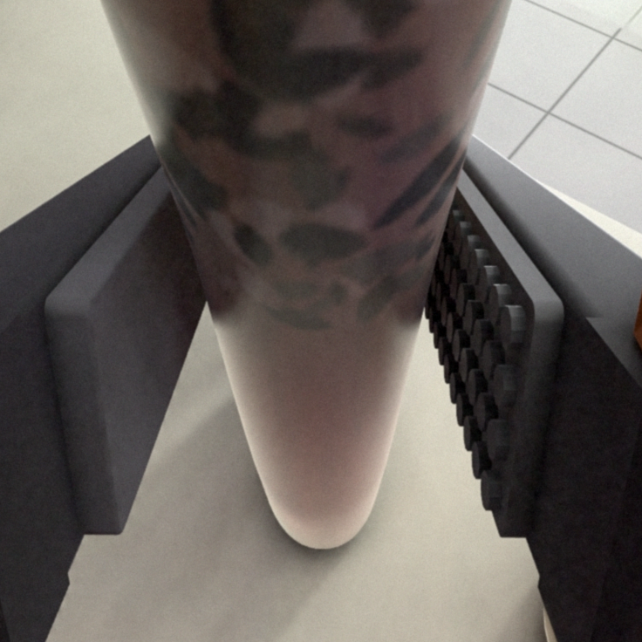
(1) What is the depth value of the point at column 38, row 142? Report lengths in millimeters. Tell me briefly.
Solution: 225 millimeters or so.
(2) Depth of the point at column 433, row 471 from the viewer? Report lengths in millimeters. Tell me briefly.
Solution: Approximately 171 millimeters.
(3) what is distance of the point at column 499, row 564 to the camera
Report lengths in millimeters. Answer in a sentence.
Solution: The depth is 160 millimeters.
